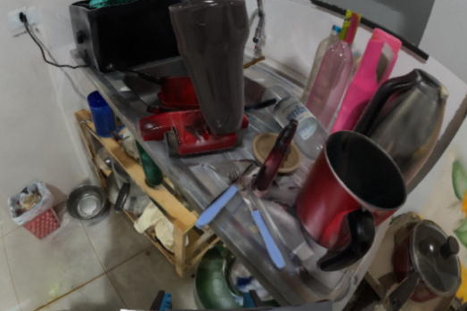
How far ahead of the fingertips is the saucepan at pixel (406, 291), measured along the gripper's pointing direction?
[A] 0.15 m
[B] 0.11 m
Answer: [B]
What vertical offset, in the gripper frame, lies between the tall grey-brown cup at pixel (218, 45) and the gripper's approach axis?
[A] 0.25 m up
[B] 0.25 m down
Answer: [A]
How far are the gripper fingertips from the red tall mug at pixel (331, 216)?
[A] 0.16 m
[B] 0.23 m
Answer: [B]
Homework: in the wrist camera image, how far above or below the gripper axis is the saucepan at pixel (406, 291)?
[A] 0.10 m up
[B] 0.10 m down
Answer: [B]
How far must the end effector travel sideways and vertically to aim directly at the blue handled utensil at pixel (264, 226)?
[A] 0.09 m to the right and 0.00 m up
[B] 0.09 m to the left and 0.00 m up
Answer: [A]
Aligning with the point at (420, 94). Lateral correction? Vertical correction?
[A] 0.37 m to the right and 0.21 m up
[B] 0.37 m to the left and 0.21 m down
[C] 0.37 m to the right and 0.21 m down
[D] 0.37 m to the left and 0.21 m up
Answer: [A]
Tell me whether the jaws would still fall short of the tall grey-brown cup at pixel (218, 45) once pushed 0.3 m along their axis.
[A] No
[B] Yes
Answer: [A]
